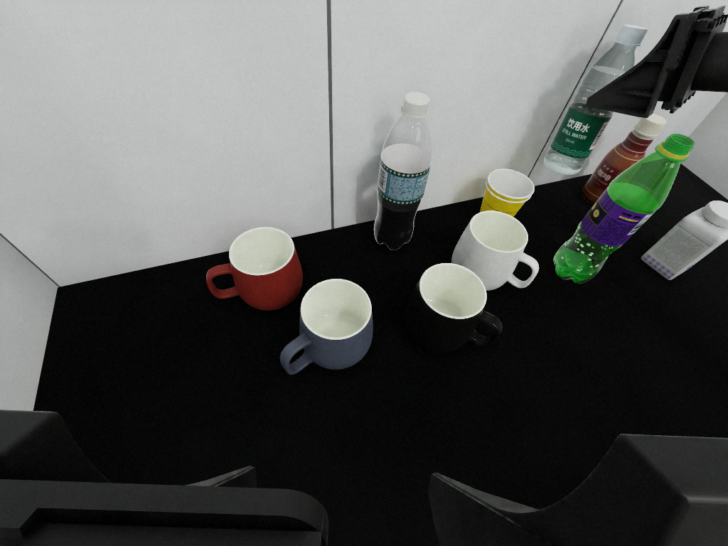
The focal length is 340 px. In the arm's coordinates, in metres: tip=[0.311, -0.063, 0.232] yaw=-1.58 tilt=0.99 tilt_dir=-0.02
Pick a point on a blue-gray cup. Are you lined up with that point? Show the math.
Blue-gray cup: at (330, 318)
Going straight down, the gripper lands at: (340, 511)
Error right in the image: about -0.028 m
Error up in the image: about 0.220 m
Image right, in the arm's axes = (cos(yaw), sin(yaw)) = (cos(-1.58), sin(-1.58)) = (-0.009, -1.000)
Image up, in the arm's axes = (-sin(yaw), cos(yaw)) = (1.000, -0.009)
Move = error right * image right + error up * image up = -0.028 * (-0.009, -1.000) + 0.220 * (1.000, -0.009) = (0.220, 0.026) m
Goal = tip + move = (0.311, -0.063) + (0.220, 0.026) = (0.531, -0.037) m
Length of the move = sqrt(0.220^2 + 0.026^2) = 0.222 m
Lined up (within 0.02 m)? 0.222 >= 0.02, so no
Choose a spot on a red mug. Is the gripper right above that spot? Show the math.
Red mug: at (275, 264)
Going straight down, the gripper lands at: (340, 511)
Error right in the image: about -0.119 m
Error up in the image: about 0.308 m
Image right, in the arm's axes = (cos(yaw), sin(yaw)) = (cos(-1.58), sin(-1.58)) = (-0.009, -1.000)
Image up, in the arm's axes = (-sin(yaw), cos(yaw)) = (1.000, -0.009)
Move = error right * image right + error up * image up = -0.119 * (-0.009, -1.000) + 0.308 * (1.000, -0.009) = (0.309, 0.116) m
Goal = tip + move = (0.311, -0.063) + (0.309, 0.116) = (0.620, 0.053) m
Length of the move = sqrt(0.309^2 + 0.116^2) = 0.330 m
Lined up (within 0.02 m)? 0.330 >= 0.02, so no
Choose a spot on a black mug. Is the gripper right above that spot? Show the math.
Black mug: at (453, 290)
Going straight down, the gripper lands at: (340, 511)
Error right in the image: about 0.142 m
Error up in the image: about 0.257 m
Image right, in the arm's axes = (cos(yaw), sin(yaw)) = (cos(-1.58), sin(-1.58)) = (-0.009, -1.000)
Image up, in the arm's axes = (-sin(yaw), cos(yaw)) = (1.000, -0.009)
Move = error right * image right + error up * image up = 0.142 * (-0.009, -1.000) + 0.257 * (1.000, -0.009) = (0.256, -0.144) m
Goal = tip + move = (0.311, -0.063) + (0.256, -0.144) = (0.567, -0.207) m
Length of the move = sqrt(0.256^2 + (-0.144)^2) = 0.294 m
Lined up (within 0.02 m)? 0.294 >= 0.02, so no
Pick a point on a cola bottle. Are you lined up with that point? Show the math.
Cola bottle: at (391, 224)
Going straight down, the gripper lands at: (340, 511)
Error right in the image: about 0.054 m
Error up in the image: about 0.355 m
Image right, in the arm's axes = (cos(yaw), sin(yaw)) = (cos(-1.58), sin(-1.58)) = (-0.009, -1.000)
Image up, in the arm's axes = (-sin(yaw), cos(yaw)) = (1.000, -0.009)
Move = error right * image right + error up * image up = 0.054 * (-0.009, -1.000) + 0.355 * (1.000, -0.009) = (0.355, -0.057) m
Goal = tip + move = (0.311, -0.063) + (0.355, -0.057) = (0.666, -0.120) m
Length of the move = sqrt(0.355^2 + (-0.057)^2) = 0.360 m
Lined up (within 0.02 m)? 0.360 >= 0.02, so no
